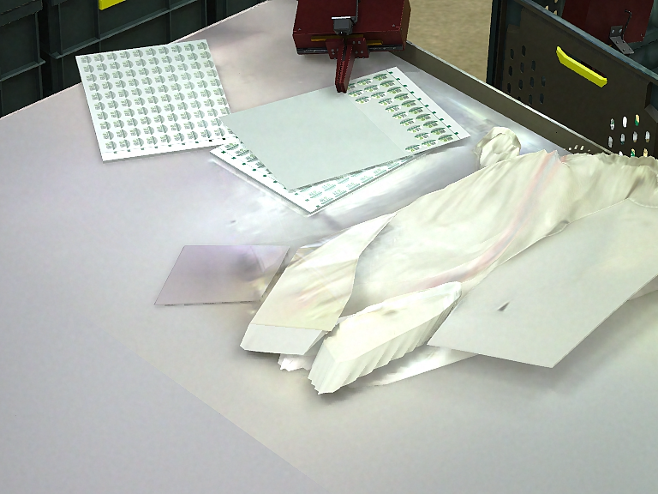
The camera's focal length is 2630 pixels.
Seen from the camera, the folded off-white sheet at pixel x=307, y=277 lies at a depth of 3.4 m.
The z-distance from the camera to point x=48, y=12 is 5.1 m.
From the viewpoint of this photo, the thin square sheet at pixel x=227, y=274 is 3.4 m away.
Measured from the camera, the sticker sheets at pixel x=319, y=199 is 3.6 m away.
Measured point to point, point x=533, y=87 and the folded bag at pixel x=379, y=329 are 0.7 m apart.
The distance of the thin square sheet at pixel x=227, y=274 from the sticker sheets at pixel x=319, y=199 is about 0.2 m.
The distance between the lens and the flat white sheet at pixel x=620, y=259 is 3.4 m.
Of point x=107, y=9 and point x=517, y=102, the one with the larger depth is point x=107, y=9.
